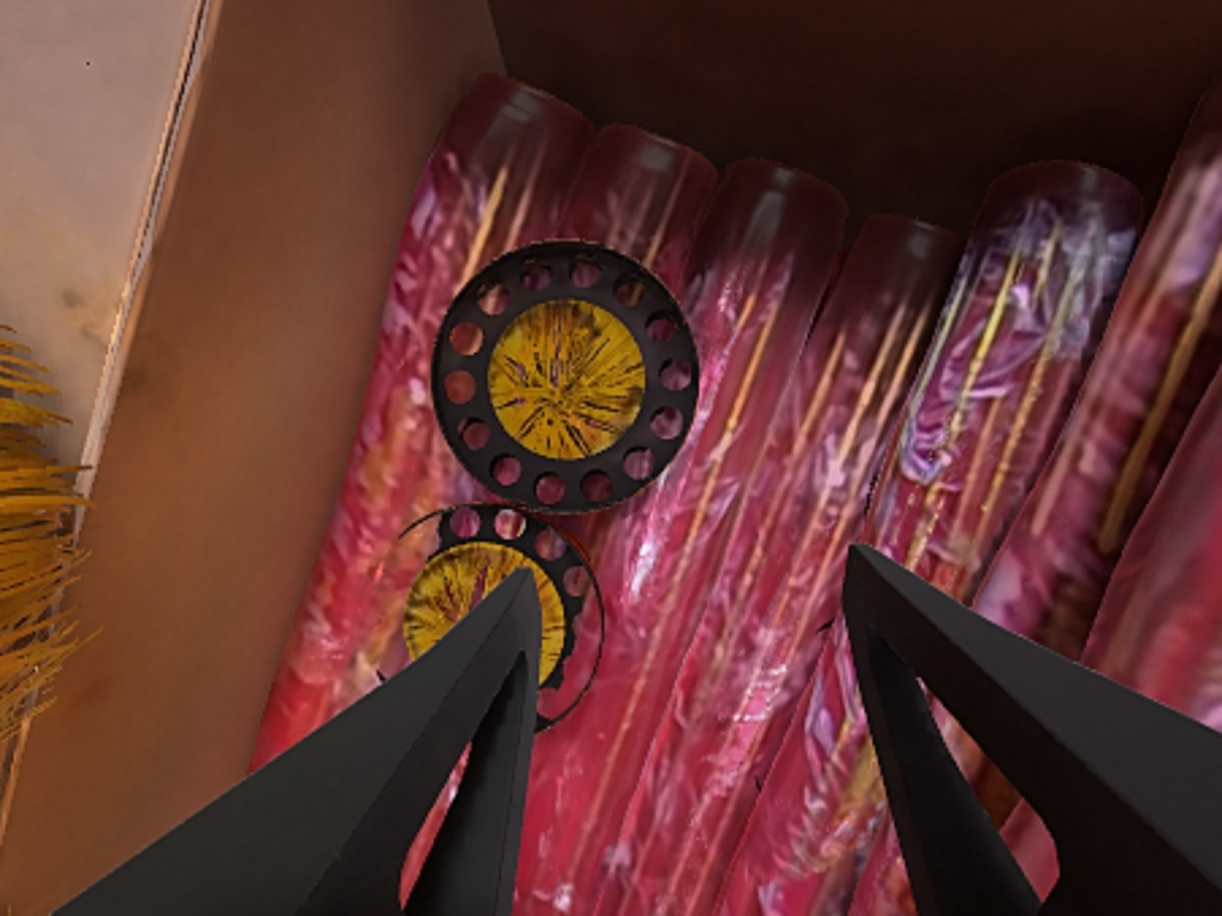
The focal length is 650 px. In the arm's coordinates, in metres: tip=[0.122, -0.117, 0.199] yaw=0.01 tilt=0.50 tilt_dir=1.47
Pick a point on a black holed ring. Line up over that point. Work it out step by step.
Black holed ring: at (478, 361)
Going straight down, the gripper lands at: (640, 469)
Gap right in the image: about -0.097 m
Gap up in the image: about 0.072 m
Image right, in the arm's axes = (cos(yaw), sin(yaw)) = (cos(0.01), sin(0.01)) = (1.000, 0.010)
Image up, in the arm's axes = (-sin(yaw), cos(yaw)) = (-0.010, 1.000)
Move = gap right * image right + gap up * image up = -0.097 * (1.000, 0.010) + 0.072 * (-0.010, 1.000) = (-0.098, 0.071) m
Goal = tip + move = (0.122, -0.117) + (-0.098, 0.071) = (0.024, -0.046) m
Length of the move = sqrt((-0.098)^2 + 0.071^2) = 0.121 m
Lined up before the move (within 0.02 m)? 0.121 >= 0.02, so no
